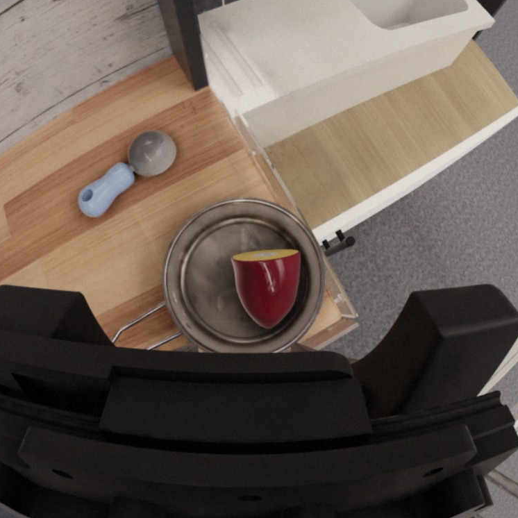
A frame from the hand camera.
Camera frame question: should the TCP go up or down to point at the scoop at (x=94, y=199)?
up
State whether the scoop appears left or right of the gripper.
left
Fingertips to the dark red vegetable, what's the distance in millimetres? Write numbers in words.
forty-one millimetres
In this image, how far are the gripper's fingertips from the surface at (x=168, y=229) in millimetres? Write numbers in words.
one hundred ten millimetres
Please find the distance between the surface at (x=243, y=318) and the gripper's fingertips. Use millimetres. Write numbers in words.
sixty-four millimetres
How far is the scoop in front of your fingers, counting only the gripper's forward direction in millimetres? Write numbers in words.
ninety-one millimetres
